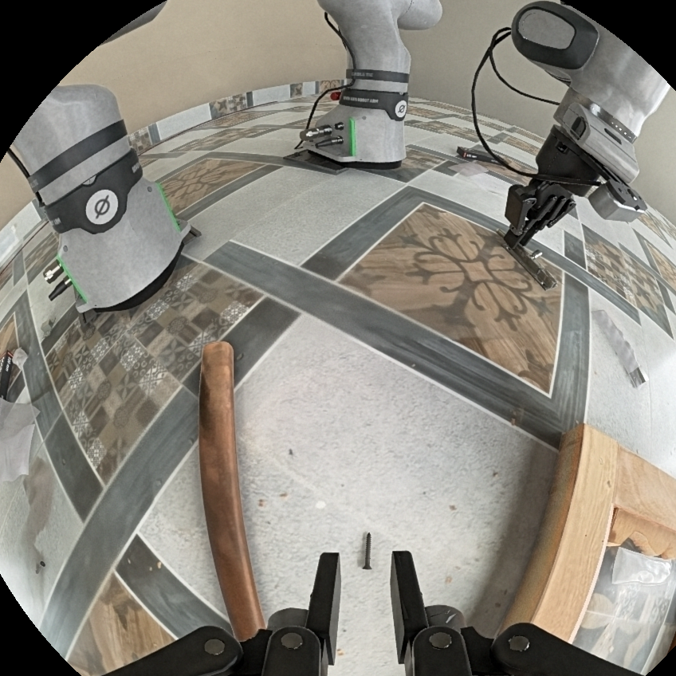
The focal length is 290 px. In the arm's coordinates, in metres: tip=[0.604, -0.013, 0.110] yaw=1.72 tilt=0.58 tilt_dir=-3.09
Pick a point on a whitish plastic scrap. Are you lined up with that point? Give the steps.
Whitish plastic scrap: pixel (624, 563)
Where the gripper would land: (356, 547)
Error right in the image ≈ 0.249 m
Error up in the image ≈ -0.068 m
Image right, in the arm's axes = (cos(yaw), sin(yaw)) = (cos(1.72), sin(1.72)) = (-0.149, 0.989)
Image up, in the arm's axes = (-sin(yaw), cos(yaw)) = (-0.989, -0.149)
Move = error right × image right + error up × image up = 0.249 × (-0.149, 0.989) + (-0.068) × (-0.989, -0.149) = (0.030, 0.256) m
Goal = tip + move = (0.604, -0.013) + (0.030, 0.256) = (0.634, 0.243) m
Distance to move = √(0.030² + 0.256²) = 0.258 m
Lined up (within 0.02 m)? 0.258 ≥ 0.02, so no
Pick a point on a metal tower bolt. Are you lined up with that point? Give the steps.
Metal tower bolt: pixel (526, 262)
Where the gripper would land: (356, 547)
Error right in the image ≈ 0.235 m
Error up in the image ≈ 0.320 m
Image right, in the arm's axes = (cos(yaw), sin(yaw)) = (cos(1.72), sin(1.72)) = (-0.149, 0.989)
Image up, in the arm's axes = (-sin(yaw), cos(yaw)) = (-0.989, -0.149)
Move = error right × image right + error up × image up = 0.235 × (-0.149, 0.989) + 0.320 × (-0.989, -0.149) = (-0.351, 0.185) m
Goal = tip + move = (0.604, -0.013) + (-0.351, 0.185) = (0.253, 0.172) m
Distance to move = √((-0.351)² + 0.185²) = 0.397 m
Lined up (within 0.02 m)? 0.397 ≥ 0.02, so no
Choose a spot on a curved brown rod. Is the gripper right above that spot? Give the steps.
Curved brown rod: pixel (245, 607)
Where the gripper would land: (356, 547)
Error right in the image ≈ -0.072 m
Error up in the image ≈ -0.046 m
Image right, in the arm's axes = (cos(yaw), sin(yaw)) = (cos(1.72), sin(1.72)) = (-0.149, 0.989)
Image up, in the arm's axes = (-sin(yaw), cos(yaw)) = (-0.989, -0.149)
Move = error right × image right + error up × image up = -0.072 × (-0.149, 0.989) + (-0.046) × (-0.989, -0.149) = (0.056, -0.064) m
Goal = tip + move = (0.604, -0.013) + (0.056, -0.064) = (0.660, -0.077) m
Distance to move = √(0.056² + (-0.064)²) = 0.085 m
Lined up (within 0.02 m)? 0.085 ≥ 0.02, so no
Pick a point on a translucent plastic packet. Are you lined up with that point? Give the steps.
Translucent plastic packet: pixel (636, 375)
Where the gripper would land: (356, 547)
Error right in the image ≈ 0.360 m
Error up in the image ≈ 0.139 m
Image right, in the arm's axes = (cos(yaw), sin(yaw)) = (cos(1.72), sin(1.72)) = (-0.149, 0.989)
Image up, in the arm's axes = (-sin(yaw), cos(yaw)) = (-0.989, -0.149)
Move = error right × image right + error up × image up = 0.360 × (-0.149, 0.989) + 0.139 × (-0.989, -0.149) = (-0.191, 0.335) m
Goal = tip + move = (0.604, -0.013) + (-0.191, 0.335) = (0.413, 0.322) m
Distance to move = √((-0.191)² + 0.335²) = 0.386 m
Lined up (within 0.02 m)? 0.386 ≥ 0.02, so no
